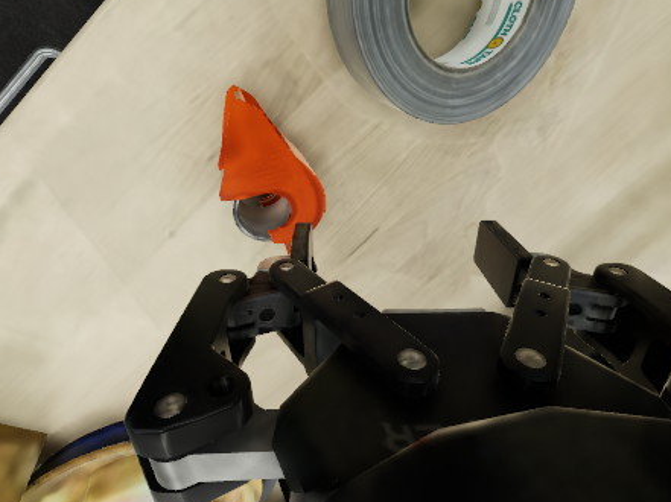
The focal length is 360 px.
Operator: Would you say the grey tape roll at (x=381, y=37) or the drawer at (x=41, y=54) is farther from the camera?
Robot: the drawer
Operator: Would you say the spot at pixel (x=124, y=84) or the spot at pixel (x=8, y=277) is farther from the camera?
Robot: the spot at pixel (x=8, y=277)
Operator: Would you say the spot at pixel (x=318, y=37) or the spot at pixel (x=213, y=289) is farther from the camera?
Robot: the spot at pixel (x=318, y=37)
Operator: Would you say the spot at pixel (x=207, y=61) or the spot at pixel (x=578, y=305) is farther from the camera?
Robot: the spot at pixel (x=207, y=61)
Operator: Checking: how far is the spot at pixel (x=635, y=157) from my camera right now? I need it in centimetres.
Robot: 35.6 centimeters
